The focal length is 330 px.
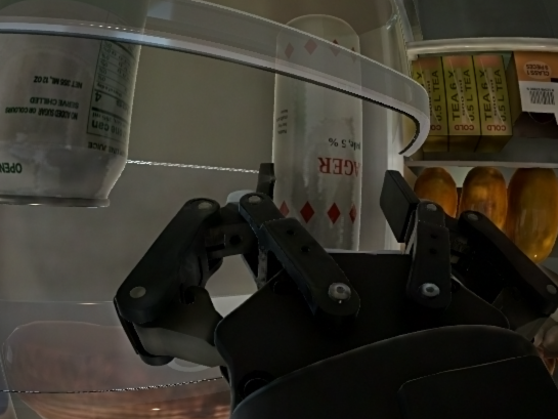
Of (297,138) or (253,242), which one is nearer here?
(253,242)

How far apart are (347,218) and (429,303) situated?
0.345 ft

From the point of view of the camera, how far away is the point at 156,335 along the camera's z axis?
7.7 centimetres

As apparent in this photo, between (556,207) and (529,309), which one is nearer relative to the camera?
(529,309)

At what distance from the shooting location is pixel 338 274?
0.083 m

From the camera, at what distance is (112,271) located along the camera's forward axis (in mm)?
185

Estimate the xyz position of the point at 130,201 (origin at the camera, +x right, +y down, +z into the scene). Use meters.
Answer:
(-0.094, -0.005, 0.191)

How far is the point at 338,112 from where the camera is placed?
173 mm

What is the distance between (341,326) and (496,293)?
0.240ft

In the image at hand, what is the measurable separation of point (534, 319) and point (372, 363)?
0.079 m

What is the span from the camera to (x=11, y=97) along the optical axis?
6.6 centimetres

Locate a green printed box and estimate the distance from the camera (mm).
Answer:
(483, 123), 417 mm

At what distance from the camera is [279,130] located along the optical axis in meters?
0.186

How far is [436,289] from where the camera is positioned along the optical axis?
0.077 m

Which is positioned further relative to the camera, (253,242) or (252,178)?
(252,178)

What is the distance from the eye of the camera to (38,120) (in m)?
0.071

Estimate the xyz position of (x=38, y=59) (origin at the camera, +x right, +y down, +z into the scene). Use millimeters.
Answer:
(-69, -43, 69)
